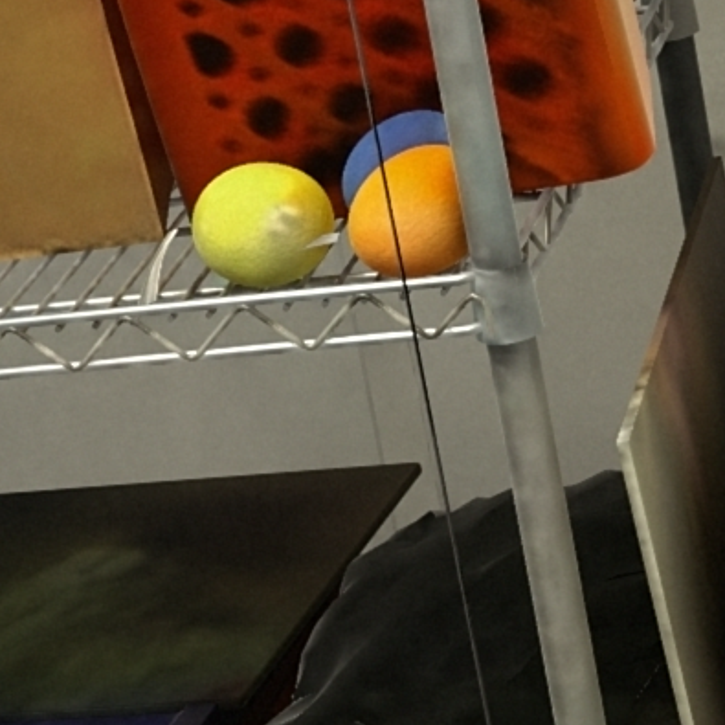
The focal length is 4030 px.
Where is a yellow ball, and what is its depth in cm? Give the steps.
Pixel: (248, 221)
Opposite edges: (196, 247), (330, 202)
Size in pixels = sqrt((330 - 196)^2 + (247 - 202)^2) = 141 px
Real size ≈ 7.2 cm
Distance = focal length * real size / size in pixels = 4030 * 7.2 / 141 = 205.8 cm
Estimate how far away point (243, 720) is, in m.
2.387
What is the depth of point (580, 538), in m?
2.407
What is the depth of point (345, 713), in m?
2.225
